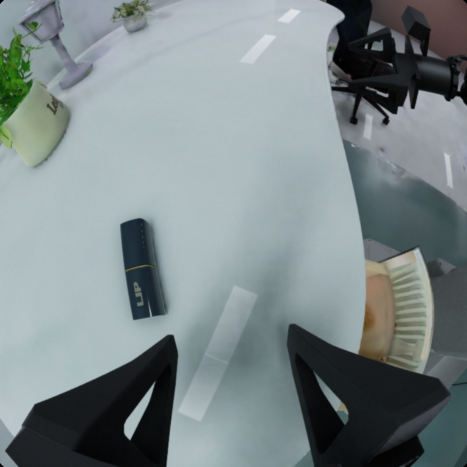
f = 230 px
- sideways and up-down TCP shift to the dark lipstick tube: 2.4 inches to the left, then 0.5 inches up.
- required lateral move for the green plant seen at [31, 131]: Left.
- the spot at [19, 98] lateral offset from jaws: 10.1 inches to the left.
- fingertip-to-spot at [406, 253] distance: 10.7 inches.
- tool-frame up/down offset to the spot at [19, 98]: 7.8 inches up.
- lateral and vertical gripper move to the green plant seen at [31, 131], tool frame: 9.4 inches to the left, then 5.9 inches up.
